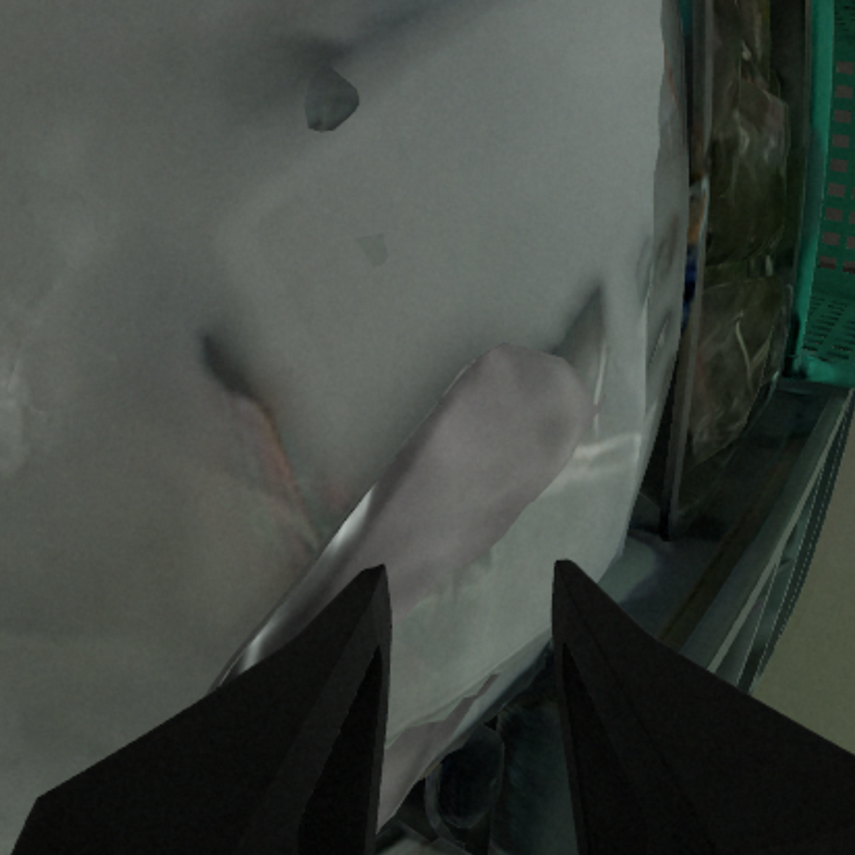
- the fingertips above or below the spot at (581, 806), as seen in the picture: Above
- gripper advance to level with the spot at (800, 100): 29.5 cm
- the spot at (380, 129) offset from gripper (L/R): Left 1.5 cm
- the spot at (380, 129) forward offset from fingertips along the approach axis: 2.4 cm
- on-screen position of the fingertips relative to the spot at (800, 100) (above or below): Below
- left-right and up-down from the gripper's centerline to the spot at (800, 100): Right 20.4 cm, up 9.2 cm
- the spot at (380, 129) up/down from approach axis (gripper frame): Up 7.5 cm
